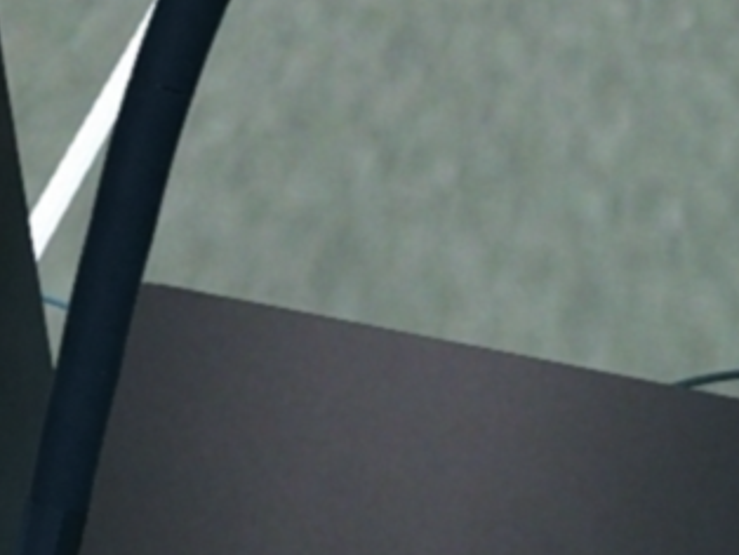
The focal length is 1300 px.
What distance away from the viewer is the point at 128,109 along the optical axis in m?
0.323

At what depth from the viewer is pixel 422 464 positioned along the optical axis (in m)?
0.881

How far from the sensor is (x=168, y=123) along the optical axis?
1.064 feet

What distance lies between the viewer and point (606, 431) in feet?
2.998

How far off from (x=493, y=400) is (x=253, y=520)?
0.651 ft

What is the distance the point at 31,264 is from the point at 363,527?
1.514 feet

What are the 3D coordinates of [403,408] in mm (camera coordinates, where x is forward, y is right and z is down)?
(914, 24, 92)

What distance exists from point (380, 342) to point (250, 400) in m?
0.110

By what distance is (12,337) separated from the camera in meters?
0.420

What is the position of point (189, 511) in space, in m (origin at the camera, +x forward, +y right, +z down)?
(0.840, -0.117, 0.153)

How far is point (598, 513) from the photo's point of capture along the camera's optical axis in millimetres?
864

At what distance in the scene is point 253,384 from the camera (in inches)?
36.16

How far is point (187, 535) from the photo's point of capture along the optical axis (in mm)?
828

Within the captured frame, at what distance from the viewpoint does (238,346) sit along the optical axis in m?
0.942

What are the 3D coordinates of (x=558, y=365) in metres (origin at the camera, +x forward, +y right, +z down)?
(0.954, 0.139, 0.065)
